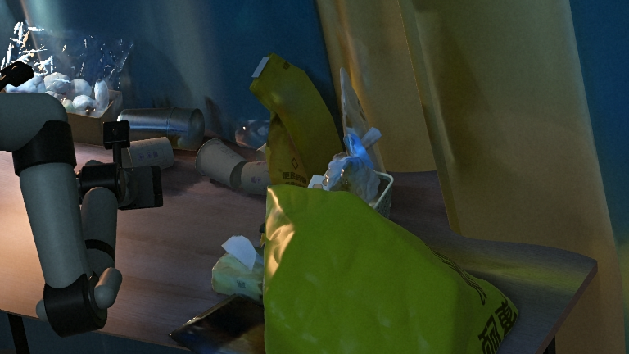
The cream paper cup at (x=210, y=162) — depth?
3.37 meters

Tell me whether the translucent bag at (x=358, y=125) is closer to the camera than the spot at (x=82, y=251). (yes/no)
no

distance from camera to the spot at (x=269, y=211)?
2.94 meters

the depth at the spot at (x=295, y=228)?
2.85 meters

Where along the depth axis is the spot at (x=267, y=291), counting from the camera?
2.81 meters

